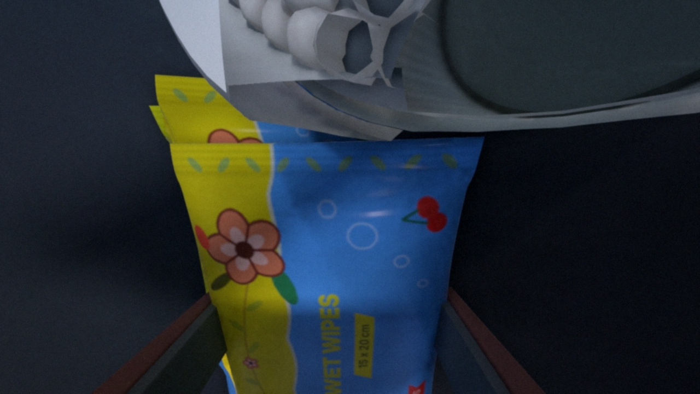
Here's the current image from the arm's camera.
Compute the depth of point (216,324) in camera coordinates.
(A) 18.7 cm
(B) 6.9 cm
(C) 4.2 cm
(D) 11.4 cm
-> B
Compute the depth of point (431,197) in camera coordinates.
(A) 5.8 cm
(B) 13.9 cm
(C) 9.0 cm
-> A
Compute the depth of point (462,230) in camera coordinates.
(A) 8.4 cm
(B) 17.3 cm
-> A
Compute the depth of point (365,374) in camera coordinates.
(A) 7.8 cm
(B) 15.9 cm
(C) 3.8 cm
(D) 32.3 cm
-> A
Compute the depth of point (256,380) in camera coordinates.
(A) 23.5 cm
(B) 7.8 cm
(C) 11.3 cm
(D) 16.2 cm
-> B
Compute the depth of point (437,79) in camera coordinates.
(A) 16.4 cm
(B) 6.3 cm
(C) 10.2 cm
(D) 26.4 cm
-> B
